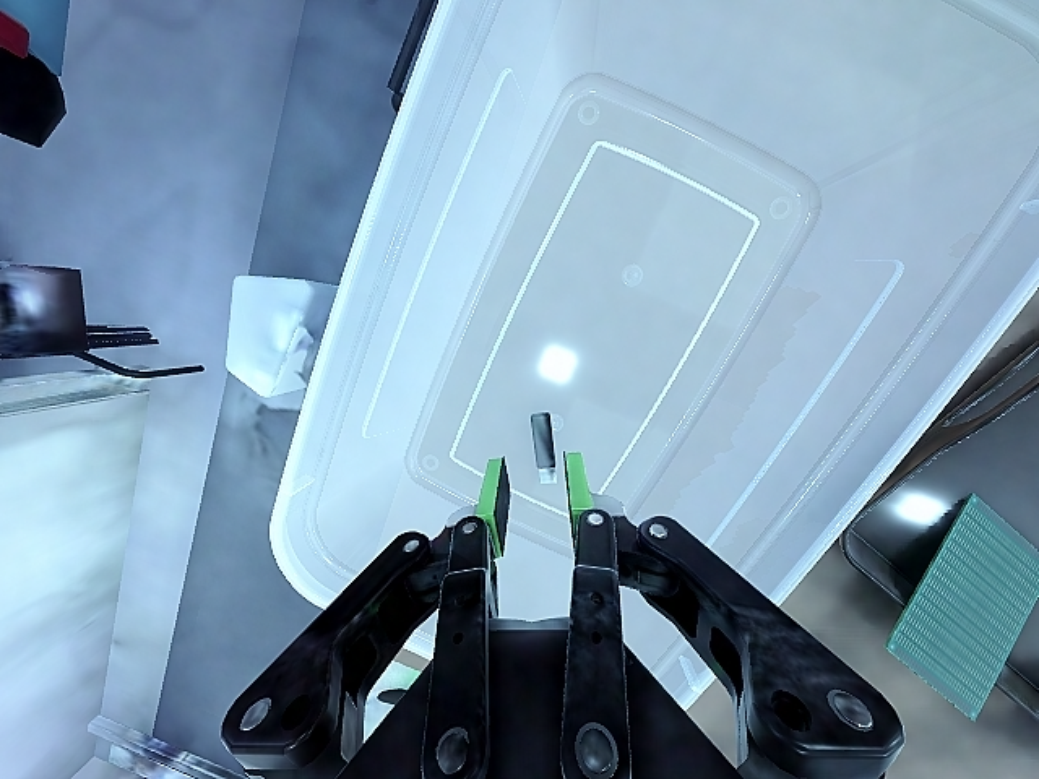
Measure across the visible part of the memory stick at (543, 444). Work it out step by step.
Real size ≈ 5.4 cm
Edges: (539, 412), (548, 483)
Size in the image = √((548 - 539)² + (483 - 412)²) = 72 px
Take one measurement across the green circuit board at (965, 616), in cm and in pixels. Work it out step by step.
Real size ≈ 12.0 cm
Edges: (928, 683), (1014, 530)
Size in the image = √((1014 - 928)² + (683 - 530)²) = 176 px
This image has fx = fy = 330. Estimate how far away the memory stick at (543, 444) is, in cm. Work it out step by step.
Distance = focal length × real size / size in the image = 330 × 5.4 / 72 = 24.8 cm
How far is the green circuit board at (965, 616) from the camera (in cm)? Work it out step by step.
Distance = focal length × real size / size in the image = 330 × 12.0 / 176 = 22.5 cm
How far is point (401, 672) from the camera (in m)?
0.462
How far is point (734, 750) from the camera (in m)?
0.283
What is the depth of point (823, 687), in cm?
6.3
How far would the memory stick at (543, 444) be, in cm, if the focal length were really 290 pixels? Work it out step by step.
Distance = focal length × real size / size in the image = 290 × 5.4 / 72 = 21.8 cm
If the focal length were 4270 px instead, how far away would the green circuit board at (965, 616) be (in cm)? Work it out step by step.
Distance = focal length × real size / size in the image = 4270 × 12.0 / 176 = 291.1 cm
